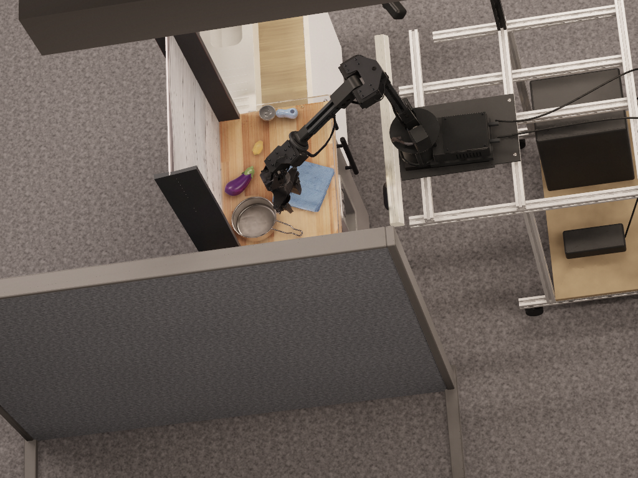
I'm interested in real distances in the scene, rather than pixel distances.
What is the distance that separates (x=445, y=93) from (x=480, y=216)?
0.85 m

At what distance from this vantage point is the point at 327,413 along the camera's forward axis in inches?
194.62

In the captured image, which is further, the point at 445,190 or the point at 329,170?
the point at 445,190

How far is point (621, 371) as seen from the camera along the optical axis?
484.1 centimetres

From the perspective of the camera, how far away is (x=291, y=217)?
4.50 metres

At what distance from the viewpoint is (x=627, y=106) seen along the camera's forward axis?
176.03 inches

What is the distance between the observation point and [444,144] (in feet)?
14.50

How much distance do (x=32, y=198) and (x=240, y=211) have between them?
998 mm

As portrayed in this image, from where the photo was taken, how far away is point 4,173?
539.4cm

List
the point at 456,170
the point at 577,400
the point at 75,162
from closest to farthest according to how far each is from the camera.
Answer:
the point at 456,170 → the point at 577,400 → the point at 75,162

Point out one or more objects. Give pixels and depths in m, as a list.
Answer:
- silver saucepan (261, 211): 4.515 m
- purple toy eggplant (236, 183): 4.537 m
- scoop (290, 113): 4.578 m

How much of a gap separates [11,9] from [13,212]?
0.60m

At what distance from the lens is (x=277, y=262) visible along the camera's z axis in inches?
165.47

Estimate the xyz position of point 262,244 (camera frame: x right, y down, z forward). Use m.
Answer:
(-0.113, 0.012, 4.218)

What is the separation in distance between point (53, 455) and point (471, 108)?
1.36 m

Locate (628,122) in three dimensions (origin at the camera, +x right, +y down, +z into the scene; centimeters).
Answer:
(73.4, -27.7, 500.0)

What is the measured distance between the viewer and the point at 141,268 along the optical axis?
4251 mm
